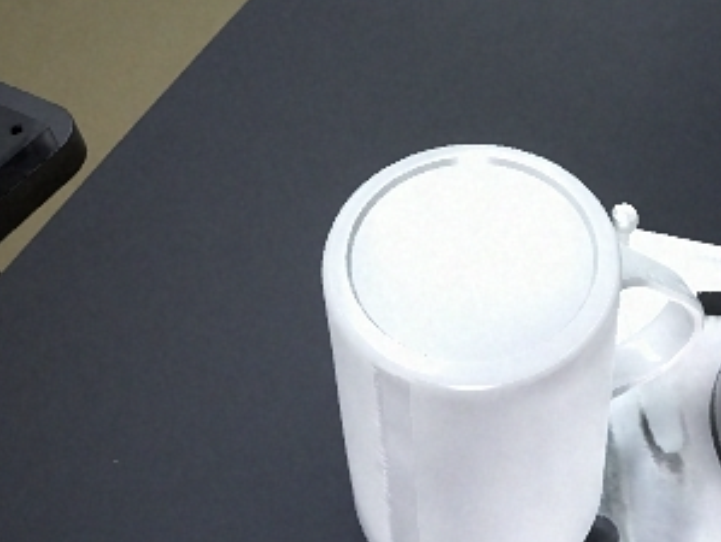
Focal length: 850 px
distant one of the spot at pixel (215, 321), the spot at pixel (365, 410): the spot at pixel (215, 321)
distance from camera to the white mug near (534, 355): 17.7cm
3D dist the spot at pixel (399, 51) to the white mug near (534, 355): 31.2cm
dist the spot at pixel (208, 112) to the spot at pixel (365, 410): 27.5cm
the spot at pixel (268, 350)-to-spot at pixel (208, 112) depth gap: 8.4cm
dist the spot at pixel (268, 350) to the spot at pixel (215, 321): 2.8cm
the spot at pixel (85, 343)-the spot at pixel (399, 51) closer to camera: the spot at pixel (85, 343)
